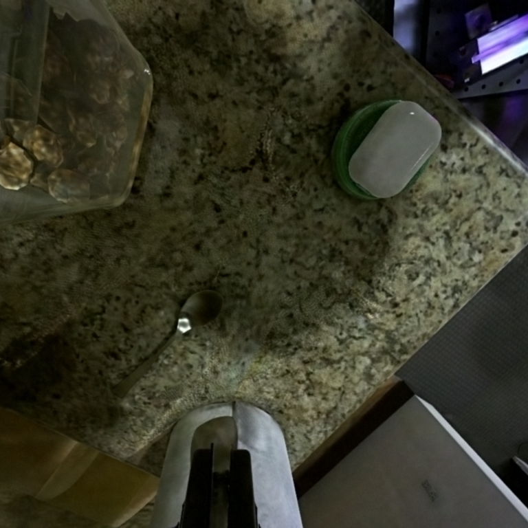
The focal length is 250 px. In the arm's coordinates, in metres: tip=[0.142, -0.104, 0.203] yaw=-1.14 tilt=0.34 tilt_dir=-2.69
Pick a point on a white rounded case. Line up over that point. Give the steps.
White rounded case: pixel (399, 153)
Going straight down, the gripper lands at: (225, 292)
Offset right in the image ~ 0.120 m
Offset up in the image ~ 0.120 m
Image right, in the arm's axes = (cos(yaw), sin(yaw)) = (cos(-1.14), sin(-1.14)) = (0.418, -0.909)
Image up, in the arm's axes = (-sin(yaw), cos(yaw)) = (0.909, 0.418)
Move = offset right * image right + offset up * image up = 0.120 * (0.418, -0.909) + 0.120 * (0.909, 0.418) = (0.159, -0.059) m
Target = tip + move = (0.142, -0.104) + (0.159, -0.059) = (0.301, -0.163) m
Distance to move = sqrt(0.159**2 + (-0.059)**2) = 0.170 m
Lined up already (within 0.02 m)? 0.170 >= 0.02, so no
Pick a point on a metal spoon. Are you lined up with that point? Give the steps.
Metal spoon: pixel (196, 317)
Going straight down, the gripper lands at: (225, 292)
Offset right in the image ~ -0.028 m
Offset up in the image ~ -0.023 m
Image right, in the arm's axes = (cos(yaw), sin(yaw)) = (cos(-1.14), sin(-1.14)) = (0.418, -0.909)
Image up, in the arm's axes = (-sin(yaw), cos(yaw)) = (0.909, 0.418)
Move = offset right * image right + offset up * image up = -0.028 * (0.418, -0.909) + (-0.023) * (0.909, 0.418) = (-0.033, 0.016) m
Target = tip + move = (0.142, -0.104) + (-0.033, 0.016) = (0.109, -0.088) m
Distance to move = sqrt((-0.033)**2 + 0.016**2) = 0.037 m
Lined up (within 0.02 m)? 0.037 >= 0.02, so no
